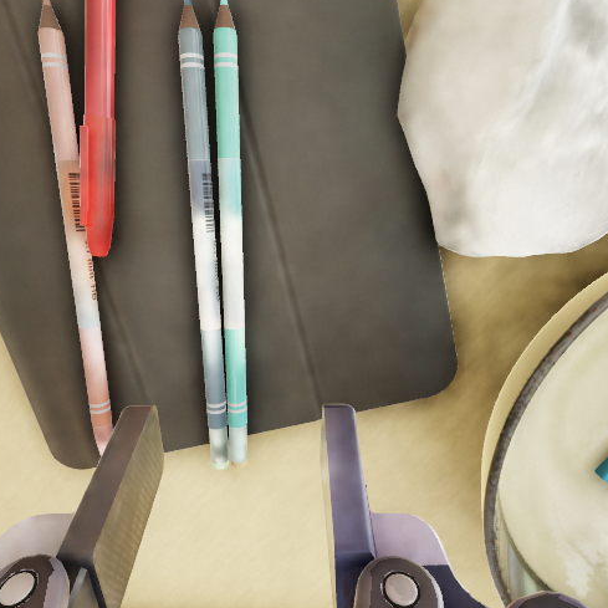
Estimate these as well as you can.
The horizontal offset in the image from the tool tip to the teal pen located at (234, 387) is nine millimetres to the left.
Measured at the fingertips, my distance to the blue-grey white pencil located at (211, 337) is seventy-three millimetres.
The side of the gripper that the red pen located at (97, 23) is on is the left.
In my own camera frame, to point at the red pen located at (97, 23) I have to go up.
